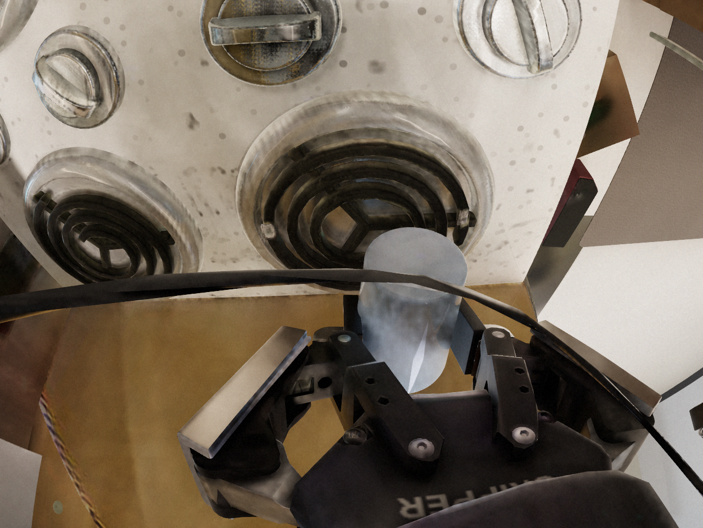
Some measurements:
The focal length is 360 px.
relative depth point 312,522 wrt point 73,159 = -83 mm.
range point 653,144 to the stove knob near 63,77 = 1158 mm.
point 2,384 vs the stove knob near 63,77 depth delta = 65 mm.
